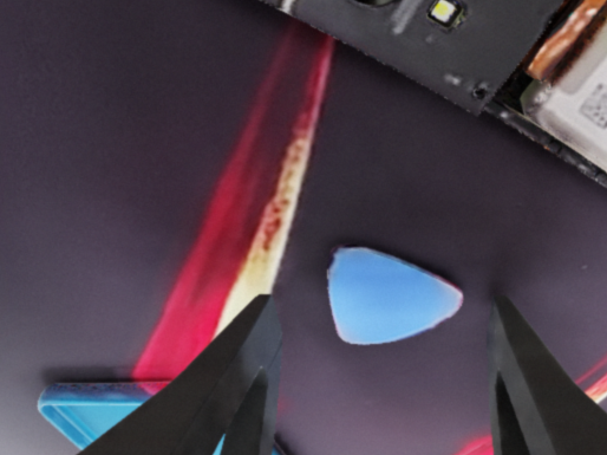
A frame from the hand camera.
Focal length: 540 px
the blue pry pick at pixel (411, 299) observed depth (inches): 4
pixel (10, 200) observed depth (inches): 5
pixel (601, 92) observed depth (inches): 3
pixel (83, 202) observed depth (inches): 4
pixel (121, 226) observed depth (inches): 5
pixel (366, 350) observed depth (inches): 5
